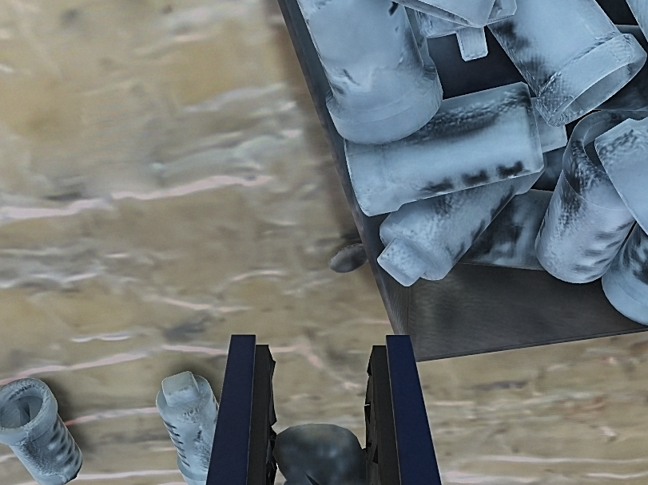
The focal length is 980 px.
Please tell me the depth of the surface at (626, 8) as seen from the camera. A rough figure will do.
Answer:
16 centimetres.
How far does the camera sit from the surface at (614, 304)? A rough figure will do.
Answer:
17 centimetres.
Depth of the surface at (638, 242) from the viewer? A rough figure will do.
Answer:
17 centimetres.
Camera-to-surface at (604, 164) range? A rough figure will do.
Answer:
14 centimetres.
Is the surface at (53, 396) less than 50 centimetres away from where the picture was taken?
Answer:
Yep.
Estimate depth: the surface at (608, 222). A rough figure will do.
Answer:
16 centimetres.
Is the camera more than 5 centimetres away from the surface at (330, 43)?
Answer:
Yep.
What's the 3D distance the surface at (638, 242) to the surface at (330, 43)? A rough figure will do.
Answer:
7 centimetres.
